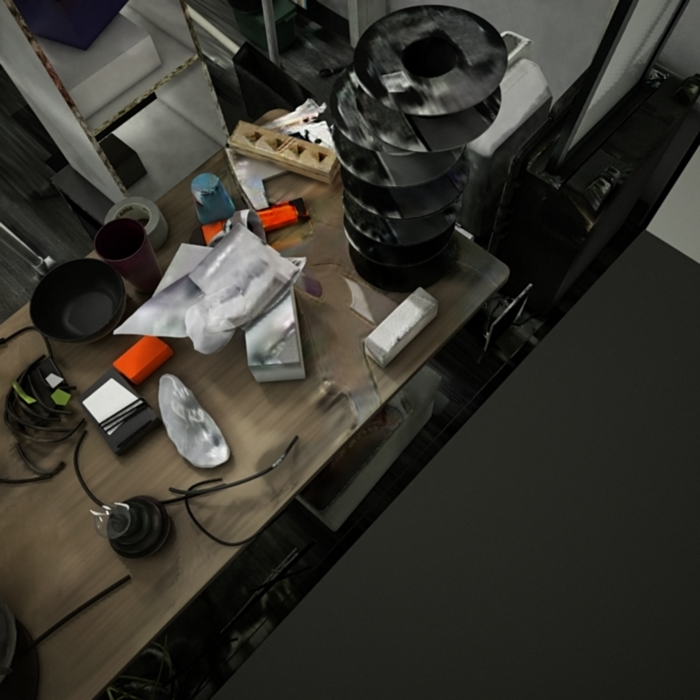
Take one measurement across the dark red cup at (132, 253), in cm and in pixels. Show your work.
Physical size ≈ 8.4 cm
Edges: (117, 271), (147, 236)
Size in the image = √((147 − 117)² + (271 − 236)²) = 46 px
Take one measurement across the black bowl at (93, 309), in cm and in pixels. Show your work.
Physical size ≈ 17.8 cm
Edges: (30, 301), (125, 301)
Size in the image = 125 − 30 = 95 px
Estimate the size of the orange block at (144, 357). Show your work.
Physical size ≈ 8.6 cm
Edges: (124, 375), (163, 341)
Size in the image = √((163 − 124)² + (375 − 341)²) = 52 px
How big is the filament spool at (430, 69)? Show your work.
Physical size ≈ 20.5 cm
Edges: (430, 5), (430, 151)
Size in the image = 151 − 5 = 146 px
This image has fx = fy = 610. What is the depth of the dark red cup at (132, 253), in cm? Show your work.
Distance from the camera = focal length × physical size / size in the image = 610 × 8.4 / 46 = 111.4 cm
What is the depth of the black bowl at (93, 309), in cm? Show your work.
Distance from the camera = focal length × physical size / size in the image = 610 × 17.8 / 95 = 114.3 cm
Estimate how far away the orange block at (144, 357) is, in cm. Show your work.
Distance from the camera = focal length × physical size / size in the image = 610 × 8.6 / 52 = 100.9 cm
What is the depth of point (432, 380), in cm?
148.3
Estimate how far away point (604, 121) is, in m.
1.00
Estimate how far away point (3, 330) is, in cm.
113.9
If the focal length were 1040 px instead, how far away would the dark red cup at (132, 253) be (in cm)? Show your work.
Distance from the camera = focal length × physical size / size in the image = 1040 × 8.4 / 46 = 189.9 cm
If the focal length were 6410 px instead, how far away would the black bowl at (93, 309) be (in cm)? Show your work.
Distance from the camera = focal length × physical size / size in the image = 6410 × 17.8 / 95 = 1201.0 cm
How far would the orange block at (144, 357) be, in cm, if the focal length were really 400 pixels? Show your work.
Distance from the camera = focal length × physical size / size in the image = 400 × 8.6 / 52 = 66.2 cm
